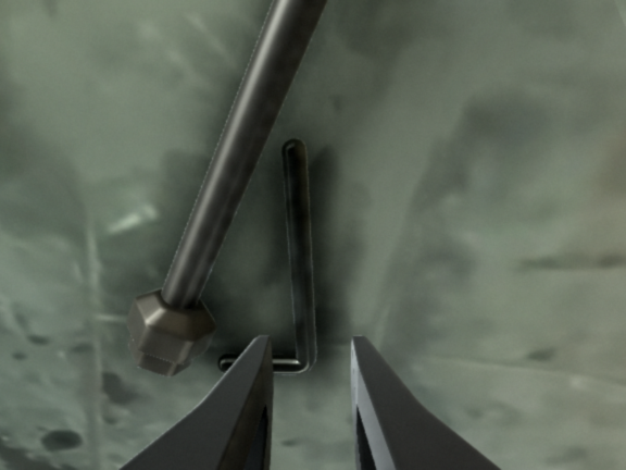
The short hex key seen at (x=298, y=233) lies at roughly 117 millimeters from the camera.
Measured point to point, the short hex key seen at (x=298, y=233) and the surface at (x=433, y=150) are 36 millimeters apart.
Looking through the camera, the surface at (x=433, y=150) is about 114 millimeters away.
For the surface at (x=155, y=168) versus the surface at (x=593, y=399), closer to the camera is the surface at (x=155, y=168).
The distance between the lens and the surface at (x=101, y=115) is 110 millimeters.
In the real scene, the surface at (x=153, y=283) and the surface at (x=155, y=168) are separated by 33 millimeters, point to point.
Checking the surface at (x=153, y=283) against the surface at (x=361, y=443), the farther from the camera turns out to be the surface at (x=153, y=283).
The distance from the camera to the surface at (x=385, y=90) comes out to 108 millimeters.
